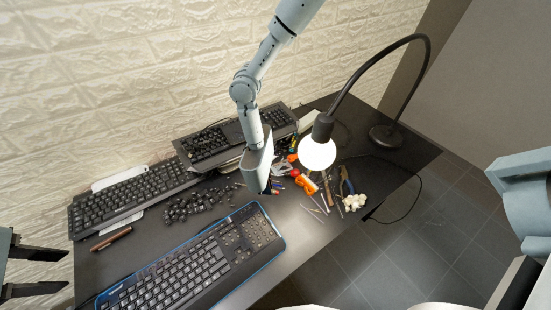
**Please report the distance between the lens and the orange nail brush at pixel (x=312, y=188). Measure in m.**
0.680 m

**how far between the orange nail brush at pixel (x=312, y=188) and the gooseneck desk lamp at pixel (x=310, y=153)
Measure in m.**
0.292 m

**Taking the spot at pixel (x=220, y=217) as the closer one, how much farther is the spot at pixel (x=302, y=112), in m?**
0.372 m

